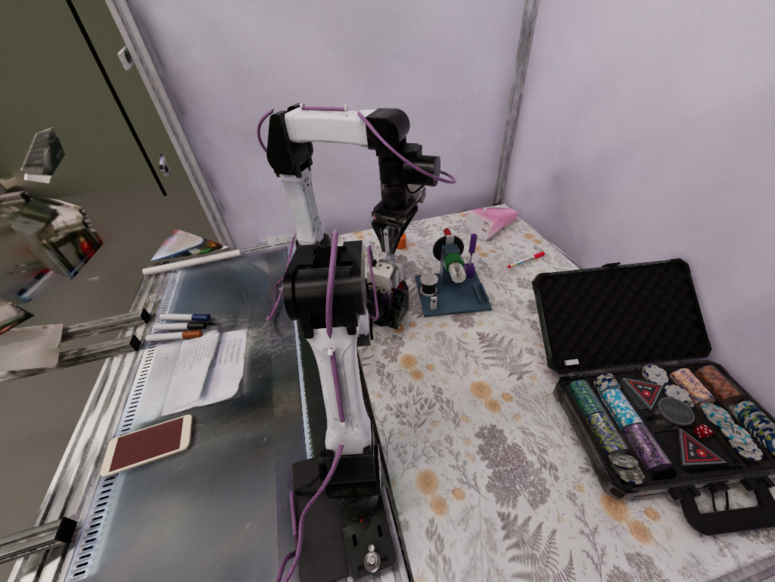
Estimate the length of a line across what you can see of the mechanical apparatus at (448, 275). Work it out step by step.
Real size ≈ 21.3 cm
Opposite edges: (440, 238), (457, 313)
Apparent size = sqrt((457 - 440)^2 + (313 - 238)^2) = 77 px
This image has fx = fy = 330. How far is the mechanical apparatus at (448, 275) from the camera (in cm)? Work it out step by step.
Depth = focal length * real size / apparent size = 330 * 21.3 / 77 = 91.3 cm
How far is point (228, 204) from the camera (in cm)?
110.0
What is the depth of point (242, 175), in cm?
105.6
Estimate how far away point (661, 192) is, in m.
0.745
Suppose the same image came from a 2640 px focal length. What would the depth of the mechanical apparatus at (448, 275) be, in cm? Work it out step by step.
Depth = focal length * real size / apparent size = 2640 * 21.3 / 77 = 730.3 cm
